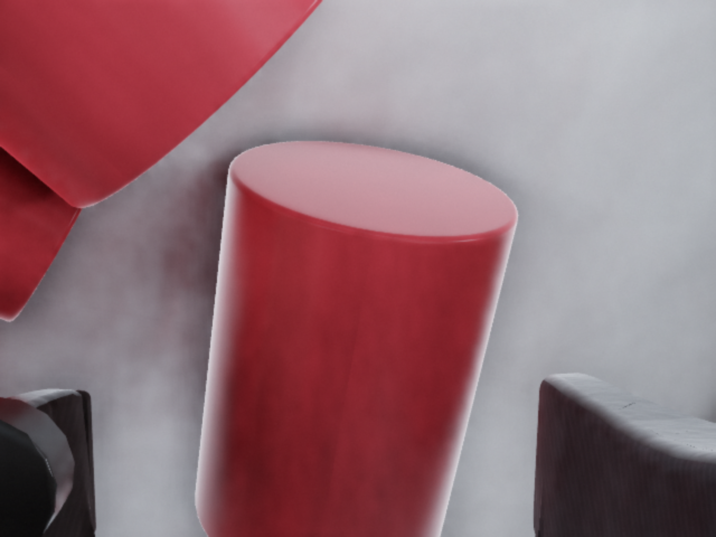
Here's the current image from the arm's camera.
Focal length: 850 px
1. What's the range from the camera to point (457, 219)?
9.6 cm.
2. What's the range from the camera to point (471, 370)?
10.3 cm.
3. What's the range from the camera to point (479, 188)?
10.9 cm.
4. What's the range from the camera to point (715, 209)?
13.5 cm.
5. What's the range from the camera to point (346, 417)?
9.7 cm.
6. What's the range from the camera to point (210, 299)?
12.7 cm.
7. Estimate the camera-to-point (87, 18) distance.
6.5 cm.
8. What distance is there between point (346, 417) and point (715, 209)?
7.5 cm.
